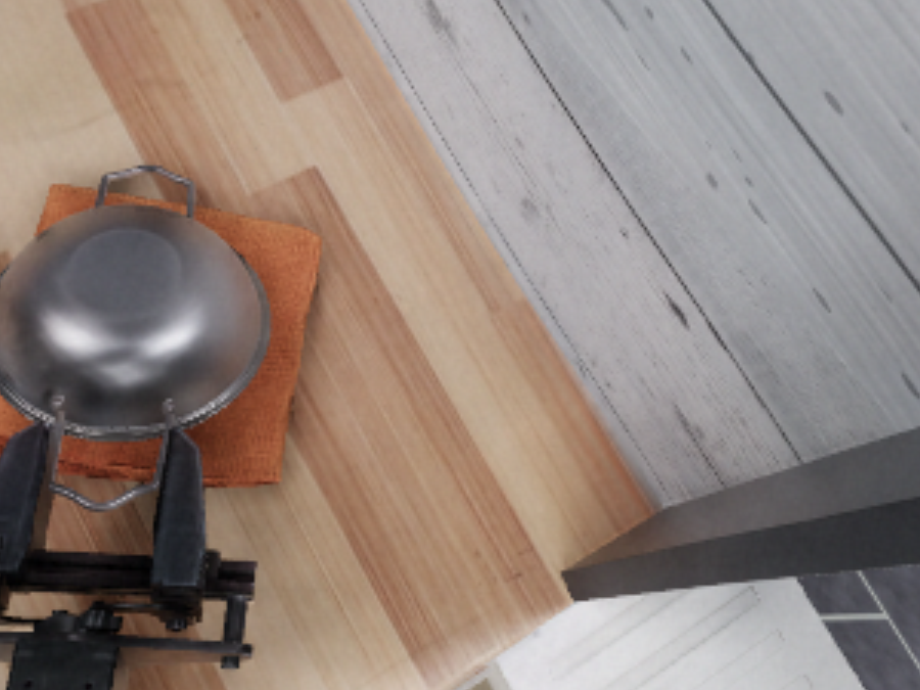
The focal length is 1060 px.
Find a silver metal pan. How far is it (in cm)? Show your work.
Location: (96, 335)
Edges: (34, 239), (200, 423)
Apparent size = √((200 − 34)² + (423 − 239)²) = 248 px
True size ≈ 8.5 cm
Distance = focal length × true size / apparent size = 1060 × 8.5 / 248 = 36.3 cm
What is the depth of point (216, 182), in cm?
42.8
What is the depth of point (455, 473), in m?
0.41
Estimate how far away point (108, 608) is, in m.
0.30
